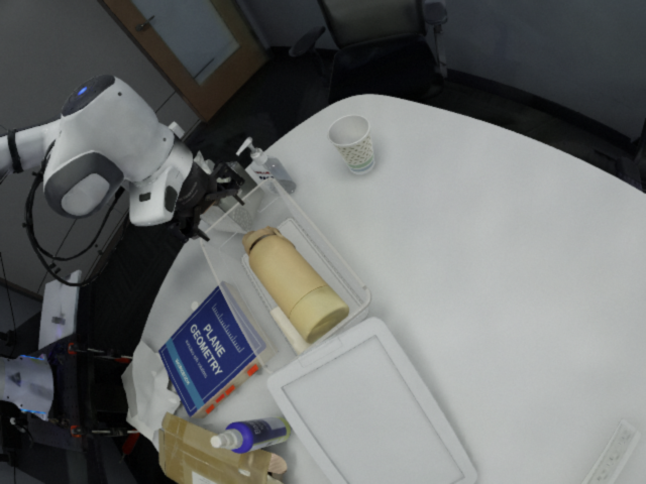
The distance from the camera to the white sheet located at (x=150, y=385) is 60.9 centimetres.
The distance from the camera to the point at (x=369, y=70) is 111.2 centimetres.
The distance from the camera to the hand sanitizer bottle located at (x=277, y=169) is 62.7 centimetres.
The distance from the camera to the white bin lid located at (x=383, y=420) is 38.2 centimetres.
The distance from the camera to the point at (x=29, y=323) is 74.5 centimetres.
